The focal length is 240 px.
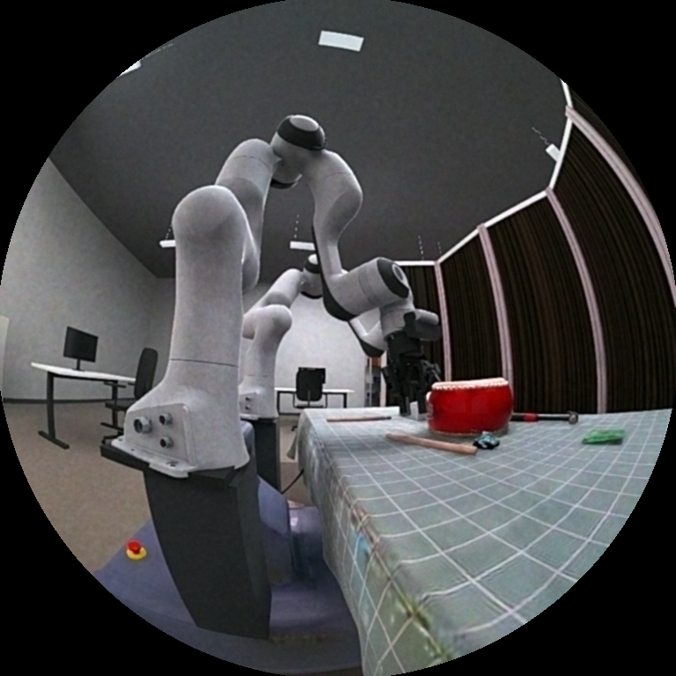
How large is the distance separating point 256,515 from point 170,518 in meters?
0.15

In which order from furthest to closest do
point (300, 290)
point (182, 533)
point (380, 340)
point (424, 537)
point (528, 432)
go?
point (300, 290), point (380, 340), point (528, 432), point (182, 533), point (424, 537)

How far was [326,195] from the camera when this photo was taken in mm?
445

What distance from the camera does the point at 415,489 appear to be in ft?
0.74

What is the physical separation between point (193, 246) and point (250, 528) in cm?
40.1

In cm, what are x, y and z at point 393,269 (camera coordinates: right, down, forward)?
(10.9, -13.4, 44.0)

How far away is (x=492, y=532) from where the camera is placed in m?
0.11

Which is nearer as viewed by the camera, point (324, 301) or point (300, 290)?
point (324, 301)

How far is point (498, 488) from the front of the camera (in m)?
0.19

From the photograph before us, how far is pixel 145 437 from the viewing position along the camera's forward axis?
222 mm

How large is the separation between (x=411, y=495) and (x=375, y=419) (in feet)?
1.89

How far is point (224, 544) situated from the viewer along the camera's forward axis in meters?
0.20

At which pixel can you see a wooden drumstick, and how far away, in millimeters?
(458, 447), 341 millimeters

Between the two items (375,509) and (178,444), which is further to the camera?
(178,444)

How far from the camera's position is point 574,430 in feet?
0.95

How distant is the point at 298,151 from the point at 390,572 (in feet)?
2.16

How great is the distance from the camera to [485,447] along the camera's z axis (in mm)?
325

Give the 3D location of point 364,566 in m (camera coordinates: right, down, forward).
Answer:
(0.024, 0.201, 0.137)
